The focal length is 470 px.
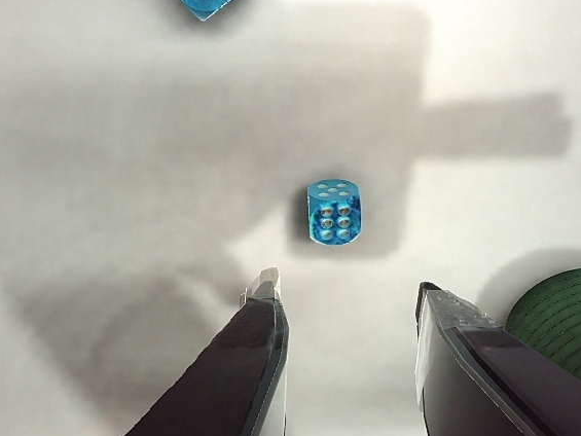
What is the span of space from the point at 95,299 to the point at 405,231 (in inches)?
3.55

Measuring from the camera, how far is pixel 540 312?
0.417 feet

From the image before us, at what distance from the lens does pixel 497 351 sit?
61 millimetres

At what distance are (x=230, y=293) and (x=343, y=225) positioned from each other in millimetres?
43

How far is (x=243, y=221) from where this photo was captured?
12.5 cm

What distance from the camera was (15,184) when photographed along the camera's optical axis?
0.393 feet

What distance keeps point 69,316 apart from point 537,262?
135mm

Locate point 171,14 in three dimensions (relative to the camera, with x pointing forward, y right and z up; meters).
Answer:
(0.101, -0.026, 0.044)

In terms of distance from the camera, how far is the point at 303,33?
0.103m

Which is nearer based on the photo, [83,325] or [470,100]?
[470,100]

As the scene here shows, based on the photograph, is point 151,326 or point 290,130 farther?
point 151,326

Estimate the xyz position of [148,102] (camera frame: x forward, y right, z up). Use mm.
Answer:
(110, -33, 27)

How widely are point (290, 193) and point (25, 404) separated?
0.383ft

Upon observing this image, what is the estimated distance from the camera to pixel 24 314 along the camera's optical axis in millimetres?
140

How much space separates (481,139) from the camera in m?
0.114

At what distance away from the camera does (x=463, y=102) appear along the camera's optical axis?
110 millimetres

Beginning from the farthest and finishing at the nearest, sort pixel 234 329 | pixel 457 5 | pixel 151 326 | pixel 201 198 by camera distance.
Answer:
pixel 151 326, pixel 201 198, pixel 457 5, pixel 234 329

